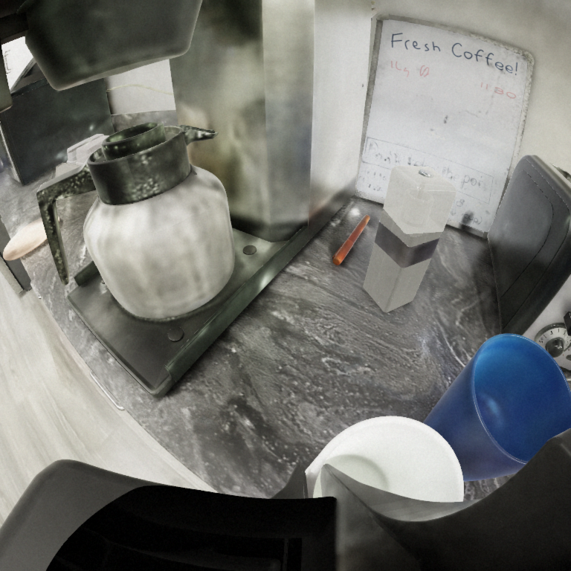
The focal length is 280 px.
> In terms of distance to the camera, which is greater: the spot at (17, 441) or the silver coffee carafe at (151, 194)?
the spot at (17, 441)
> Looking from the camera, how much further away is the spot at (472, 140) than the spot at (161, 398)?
0.125 metres
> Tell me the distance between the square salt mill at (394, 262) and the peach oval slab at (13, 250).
0.693 metres
